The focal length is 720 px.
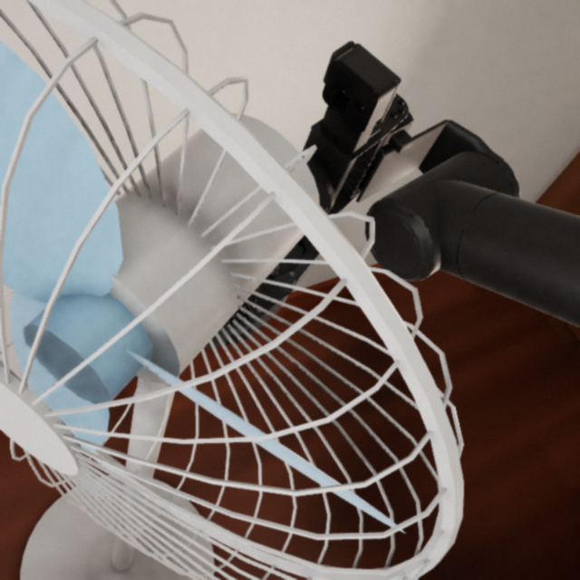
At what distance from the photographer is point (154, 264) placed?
36.7 cm

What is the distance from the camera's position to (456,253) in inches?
21.80

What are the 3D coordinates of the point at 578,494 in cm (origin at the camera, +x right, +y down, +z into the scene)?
(64.5, 45.6, 161.3)

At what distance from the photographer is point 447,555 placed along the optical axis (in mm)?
1473

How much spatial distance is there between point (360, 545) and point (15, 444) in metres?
1.113

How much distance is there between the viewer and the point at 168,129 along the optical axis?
0.212m

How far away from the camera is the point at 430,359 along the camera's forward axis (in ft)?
5.574

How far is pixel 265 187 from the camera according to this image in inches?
8.66

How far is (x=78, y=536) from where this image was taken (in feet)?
4.235

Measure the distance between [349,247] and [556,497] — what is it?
155.9cm

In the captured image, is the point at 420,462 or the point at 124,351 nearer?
the point at 124,351

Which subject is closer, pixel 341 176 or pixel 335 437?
pixel 341 176

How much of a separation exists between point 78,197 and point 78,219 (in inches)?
0.53

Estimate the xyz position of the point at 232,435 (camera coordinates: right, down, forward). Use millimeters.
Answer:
(-119, 301, 1493)

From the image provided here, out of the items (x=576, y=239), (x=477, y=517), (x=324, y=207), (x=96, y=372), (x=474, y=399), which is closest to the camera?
(x=96, y=372)

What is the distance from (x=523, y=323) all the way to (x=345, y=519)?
0.706 meters

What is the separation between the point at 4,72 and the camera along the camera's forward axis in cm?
29.3
